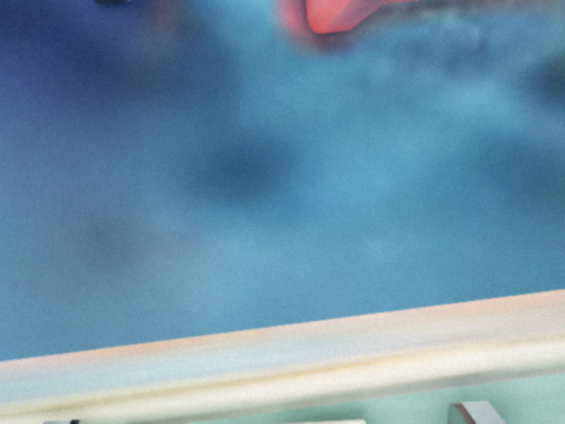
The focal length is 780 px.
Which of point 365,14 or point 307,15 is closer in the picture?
point 365,14

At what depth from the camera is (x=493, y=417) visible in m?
0.138

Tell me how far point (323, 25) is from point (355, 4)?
0.299 ft

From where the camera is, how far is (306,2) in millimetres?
861

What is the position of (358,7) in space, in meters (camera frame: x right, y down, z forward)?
(0.075, -0.202, 0.766)

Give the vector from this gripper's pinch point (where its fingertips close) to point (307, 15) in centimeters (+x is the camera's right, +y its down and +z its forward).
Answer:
(3.1, -26.7, 71.6)

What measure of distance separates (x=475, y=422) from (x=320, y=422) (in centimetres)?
3.0

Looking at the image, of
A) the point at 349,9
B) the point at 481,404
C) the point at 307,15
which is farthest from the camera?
the point at 307,15

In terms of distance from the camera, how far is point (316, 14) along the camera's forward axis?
32.45 inches

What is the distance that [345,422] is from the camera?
0.149 m

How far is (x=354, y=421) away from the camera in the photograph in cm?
14.9

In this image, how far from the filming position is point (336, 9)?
0.765 meters

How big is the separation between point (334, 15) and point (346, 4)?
0.044 meters

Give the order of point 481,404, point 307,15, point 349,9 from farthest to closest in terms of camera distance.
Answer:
point 307,15 → point 349,9 → point 481,404

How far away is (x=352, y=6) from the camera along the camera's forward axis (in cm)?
75.7

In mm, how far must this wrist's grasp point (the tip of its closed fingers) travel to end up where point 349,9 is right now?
667

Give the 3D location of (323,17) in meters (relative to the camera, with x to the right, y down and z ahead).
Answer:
(0.043, -0.203, 0.809)

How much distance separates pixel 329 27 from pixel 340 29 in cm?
2.5

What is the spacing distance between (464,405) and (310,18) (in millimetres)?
755

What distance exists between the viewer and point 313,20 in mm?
846

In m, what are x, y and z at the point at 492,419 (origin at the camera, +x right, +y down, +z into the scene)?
(0.037, 0.037, 0.137)

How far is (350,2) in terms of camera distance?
738 millimetres
